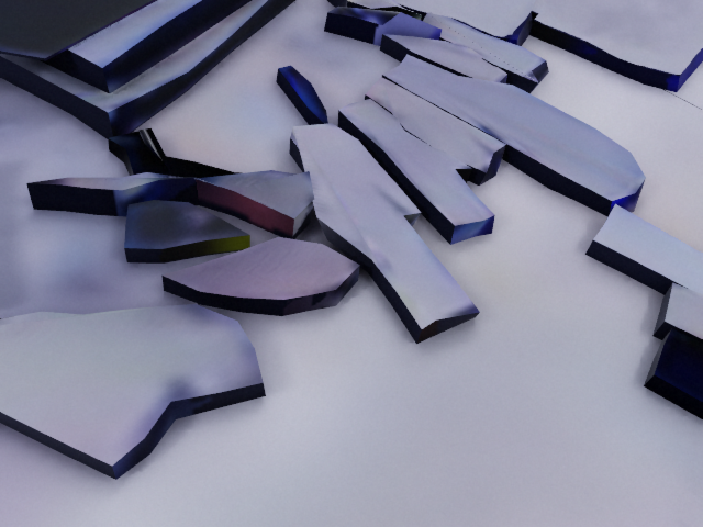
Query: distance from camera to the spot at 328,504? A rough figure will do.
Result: approx. 20 in
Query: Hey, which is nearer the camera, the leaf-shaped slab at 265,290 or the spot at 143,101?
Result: the leaf-shaped slab at 265,290
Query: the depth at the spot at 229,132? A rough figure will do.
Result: approx. 31 in
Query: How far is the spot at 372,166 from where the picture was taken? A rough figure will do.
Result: approx. 29 in
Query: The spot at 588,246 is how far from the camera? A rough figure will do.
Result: approx. 29 in
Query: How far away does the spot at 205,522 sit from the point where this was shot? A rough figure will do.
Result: approx. 20 in
